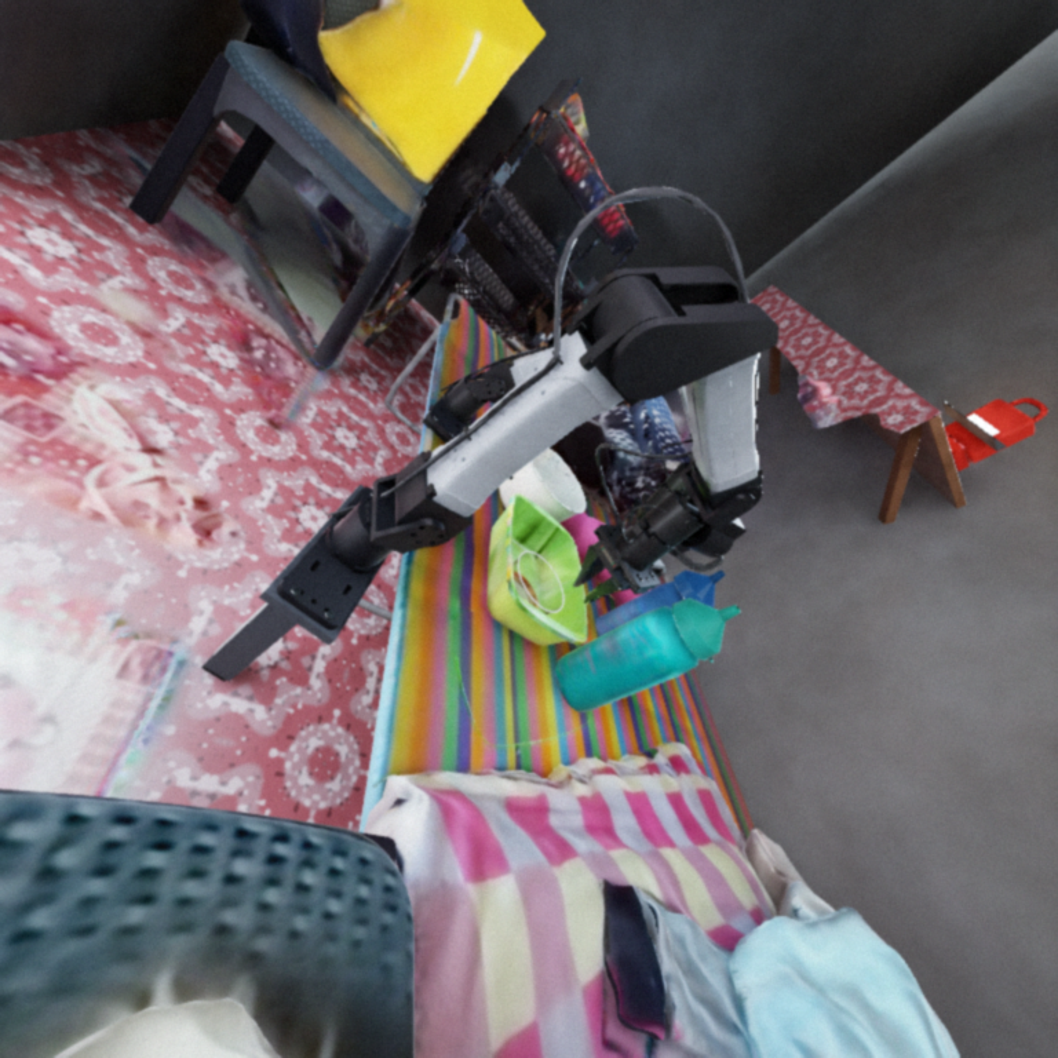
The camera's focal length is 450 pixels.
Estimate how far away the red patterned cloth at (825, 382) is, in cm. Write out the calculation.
True size: about 18.7 cm
Edges: (804, 411), (853, 346)
Apparent size = sqrt((853 - 804)^2 + (411 - 346)^2) = 81 px
Depth = focal length * true size / apparent size = 450 * 18.7 / 81 = 103.9 cm
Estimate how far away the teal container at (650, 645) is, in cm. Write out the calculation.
True size: about 9.2 cm
Edges: (607, 632), (637, 691)
Apparent size = sqrt((637 - 607)^2 + (691 - 632)^2) = 66 px
Depth = focal length * true size / apparent size = 450 * 9.2 / 66 = 62.7 cm
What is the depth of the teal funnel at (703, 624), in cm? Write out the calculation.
True size: about 7.2 cm
Edges: (698, 658), (706, 605)
Apparent size = sqrt((706 - 698)^2 + (658 - 605)^2) = 54 px
Depth = focal length * true size / apparent size = 450 * 7.2 / 54 = 60.0 cm
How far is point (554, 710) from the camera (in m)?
0.670
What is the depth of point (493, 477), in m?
0.434
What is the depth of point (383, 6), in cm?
100.5
